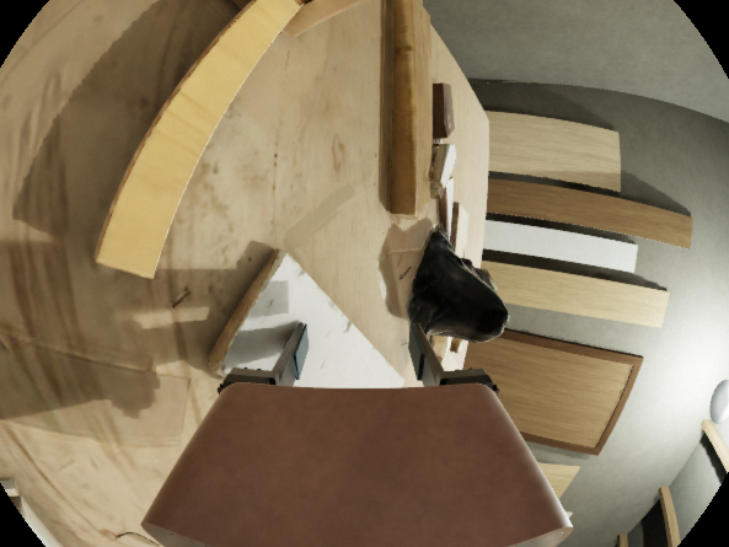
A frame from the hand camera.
[request] the depth at the black bag near (472, 309)?
[reply] 391 mm.
[request] Estimate how far from the lens the wooden batten near (411, 175) is.
[reply] 312 mm.
[request] Are the camera and the white wood offcut near (439, 181) separated by more than 700 mm? Answer yes or no.
[reply] No.
[request] What's the camera's distance to point (355, 175)?
[reply] 272 mm.
[request] Give me the depth of point (234, 230).
[reply] 173 mm.
